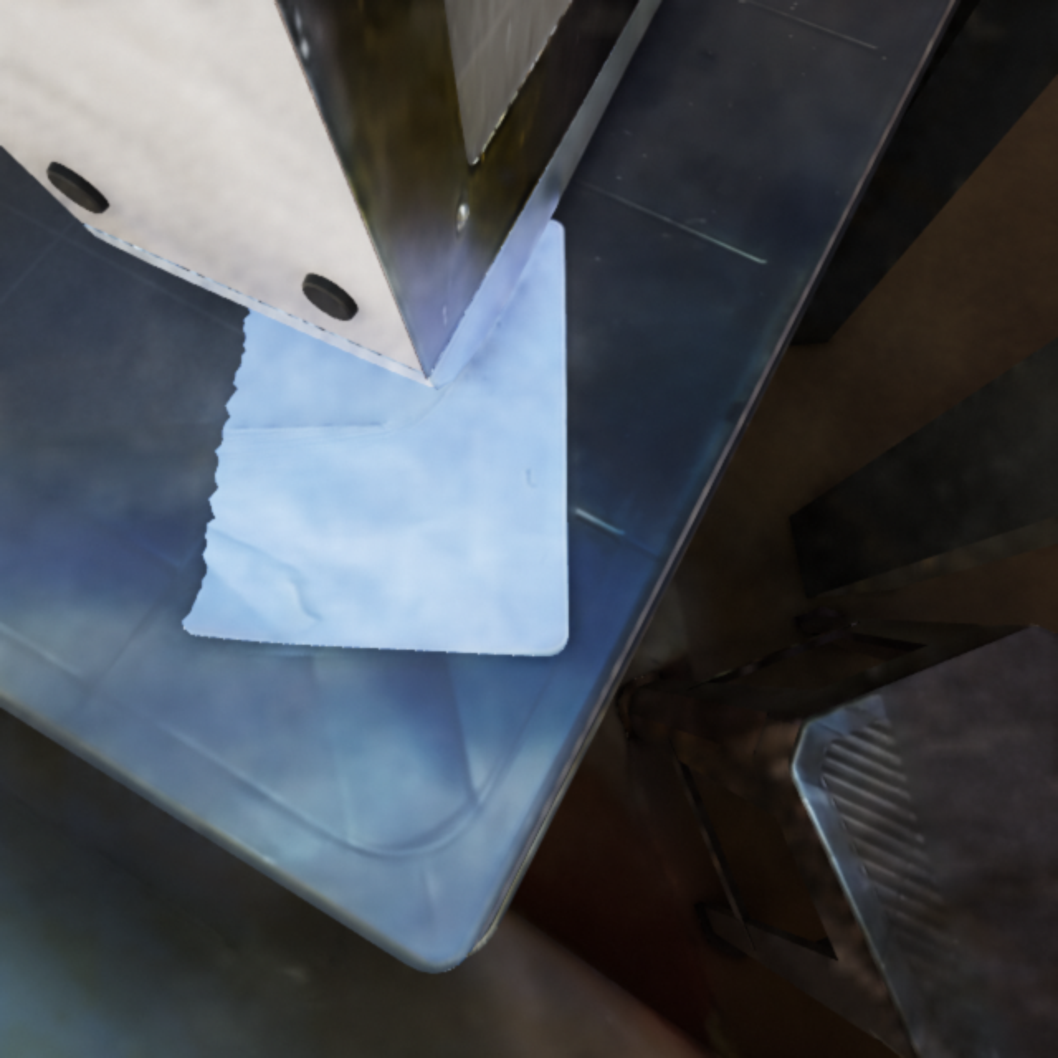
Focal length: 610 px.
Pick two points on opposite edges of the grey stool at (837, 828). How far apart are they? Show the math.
Physical span ~ 47.5 cm
Opposite edges: (837, 612), (837, 1013)
Span in the image = 1013 - 612 = 401 px
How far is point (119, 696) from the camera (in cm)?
27.8
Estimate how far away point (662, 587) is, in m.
0.328
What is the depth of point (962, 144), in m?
0.705
